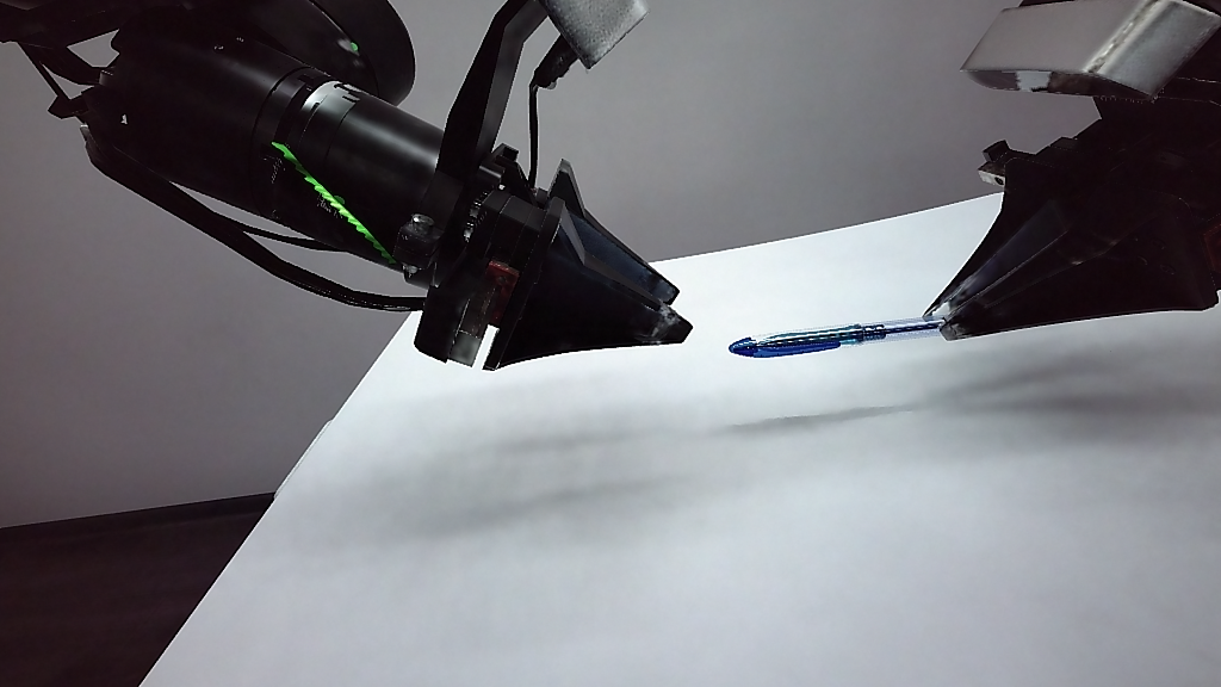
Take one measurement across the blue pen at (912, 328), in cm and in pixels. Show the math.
Actual size ≈ 3.8 cm
Edges: (864, 333), (943, 325)
Size in the image = √((943 − 864)² + (333 − 325)²) = 79 px
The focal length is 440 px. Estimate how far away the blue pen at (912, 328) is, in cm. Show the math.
Distance from the camera = focal length × actual size / size in the image = 440 × 3.8 / 79 = 21.2 cm
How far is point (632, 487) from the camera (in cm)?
23.8
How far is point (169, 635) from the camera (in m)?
0.93
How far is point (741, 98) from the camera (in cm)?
71.1
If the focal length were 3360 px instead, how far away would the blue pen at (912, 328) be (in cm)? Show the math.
Distance from the camera = focal length × actual size / size in the image = 3360 × 3.8 / 79 = 161.6 cm
